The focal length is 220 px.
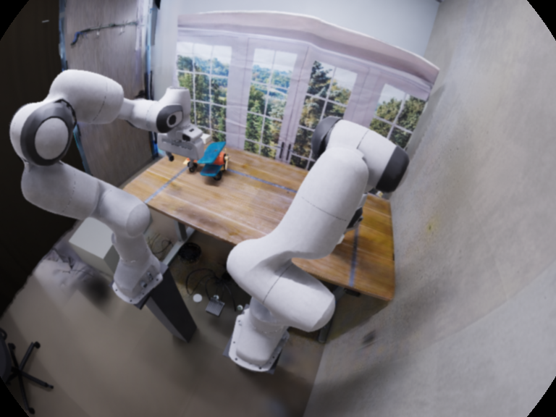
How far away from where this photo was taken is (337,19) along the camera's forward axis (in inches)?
52.66

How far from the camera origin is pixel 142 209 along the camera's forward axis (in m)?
0.50

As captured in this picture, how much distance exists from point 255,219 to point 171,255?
110.0 cm

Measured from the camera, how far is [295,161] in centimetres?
144.0

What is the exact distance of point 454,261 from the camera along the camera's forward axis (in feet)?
1.78

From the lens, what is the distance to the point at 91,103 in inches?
11.57

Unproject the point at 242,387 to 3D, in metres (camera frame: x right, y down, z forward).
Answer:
(-0.233, 1.166, 1.118)

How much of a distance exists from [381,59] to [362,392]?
154.2 cm

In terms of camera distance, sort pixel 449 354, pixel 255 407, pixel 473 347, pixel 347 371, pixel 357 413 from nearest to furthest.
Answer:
pixel 473 347 → pixel 449 354 → pixel 357 413 → pixel 347 371 → pixel 255 407

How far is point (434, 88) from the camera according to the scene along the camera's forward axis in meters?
1.00

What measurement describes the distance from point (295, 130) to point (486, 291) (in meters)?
1.23

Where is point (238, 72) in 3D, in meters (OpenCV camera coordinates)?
(-0.234, -0.807, 1.149)

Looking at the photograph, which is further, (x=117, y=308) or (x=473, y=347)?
(x=117, y=308)

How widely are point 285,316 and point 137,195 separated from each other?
102.1 cm

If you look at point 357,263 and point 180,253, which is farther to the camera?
point 180,253

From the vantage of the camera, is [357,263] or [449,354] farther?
[357,263]

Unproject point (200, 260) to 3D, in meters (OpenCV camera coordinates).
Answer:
(-0.661, 0.440, 1.789)

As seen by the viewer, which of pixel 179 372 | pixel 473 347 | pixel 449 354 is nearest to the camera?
pixel 473 347

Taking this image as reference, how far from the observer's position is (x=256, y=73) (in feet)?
3.70

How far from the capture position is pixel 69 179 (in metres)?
0.31

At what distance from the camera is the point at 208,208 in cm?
105.2

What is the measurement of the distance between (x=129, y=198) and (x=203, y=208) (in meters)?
0.56

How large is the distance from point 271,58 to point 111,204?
1082mm
